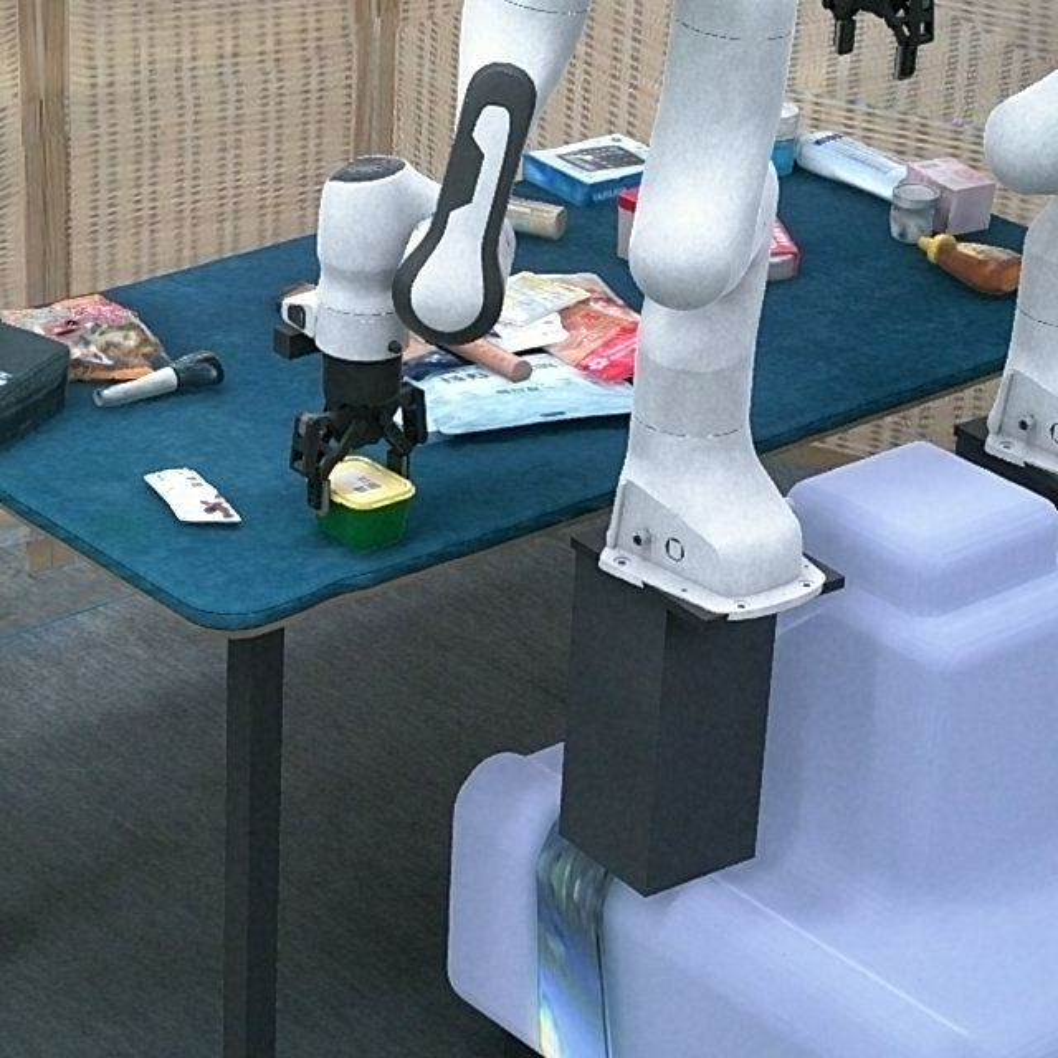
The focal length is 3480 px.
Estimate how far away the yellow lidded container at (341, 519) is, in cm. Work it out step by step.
Physical span: about 8.6 cm
Edges: (317, 526), (404, 523)
Apparent span = sqrt((404 - 317)^2 + (526 - 523)^2) = 87 px
Depth = focal length * physical span / apparent span = 3480 * 8.6 / 87 = 344.0 cm
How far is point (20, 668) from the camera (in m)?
4.610
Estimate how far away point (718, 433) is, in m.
3.221
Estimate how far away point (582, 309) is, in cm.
379.3
